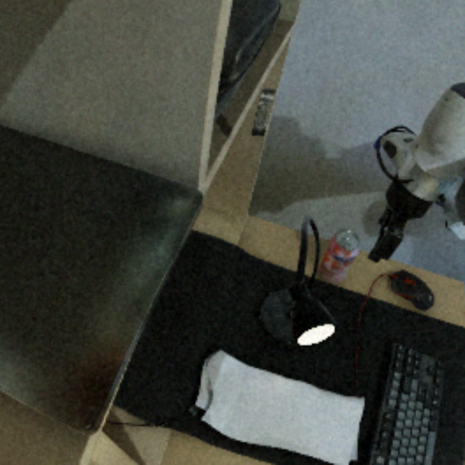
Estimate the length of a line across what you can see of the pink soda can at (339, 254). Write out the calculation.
Real size ≈ 12.3 cm
Opposite edges: (326, 281), (352, 231)
Size in the image = √((352 - 326)² + (281 - 231)²) = 56 px
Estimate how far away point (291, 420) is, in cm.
66.6
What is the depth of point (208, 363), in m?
0.659
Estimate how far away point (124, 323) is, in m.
0.213
